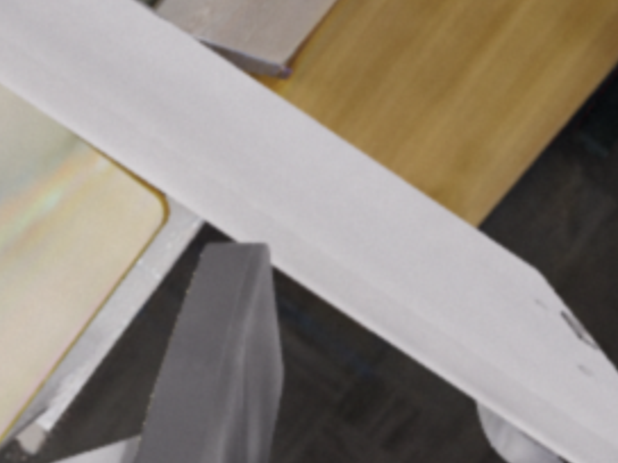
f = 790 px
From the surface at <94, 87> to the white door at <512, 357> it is 11 centimetres.
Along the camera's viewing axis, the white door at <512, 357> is 18 centimetres out.
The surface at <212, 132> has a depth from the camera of 21 centimetres.
